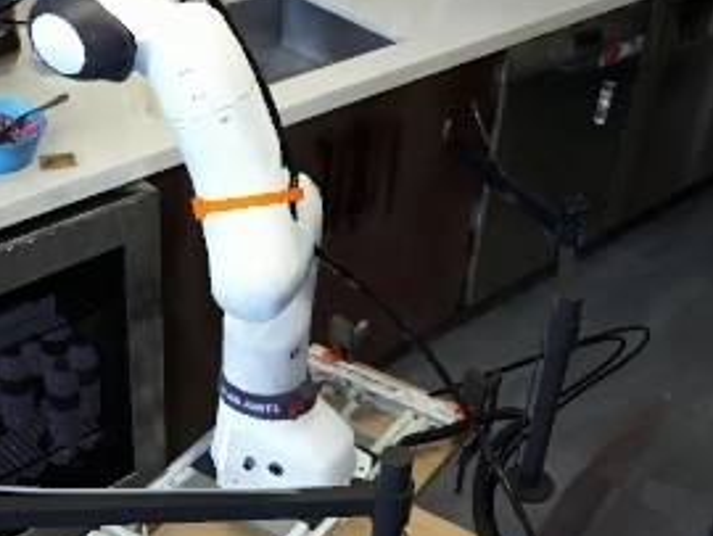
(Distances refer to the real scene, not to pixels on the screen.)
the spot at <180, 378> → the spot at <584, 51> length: 1.30m.
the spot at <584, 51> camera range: 3.02m.
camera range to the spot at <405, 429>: 1.75m.
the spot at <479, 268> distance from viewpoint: 3.16m.
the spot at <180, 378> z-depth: 2.51m.
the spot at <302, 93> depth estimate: 2.42m.
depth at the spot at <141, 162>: 2.16m.
